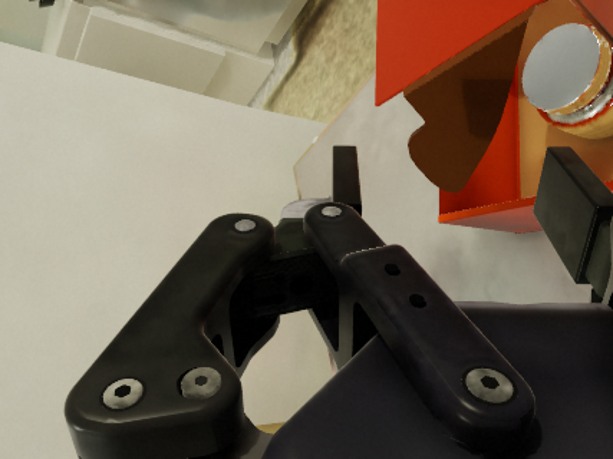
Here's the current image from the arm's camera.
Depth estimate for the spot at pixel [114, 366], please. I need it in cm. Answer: 8.3 cm
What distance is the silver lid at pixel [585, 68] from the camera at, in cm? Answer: 38.3 cm
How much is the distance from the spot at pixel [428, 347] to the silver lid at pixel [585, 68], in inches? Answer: 14.7 in
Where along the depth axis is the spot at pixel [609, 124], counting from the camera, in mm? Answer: 404 mm
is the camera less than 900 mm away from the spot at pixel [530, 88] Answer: yep
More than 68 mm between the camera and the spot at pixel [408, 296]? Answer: yep
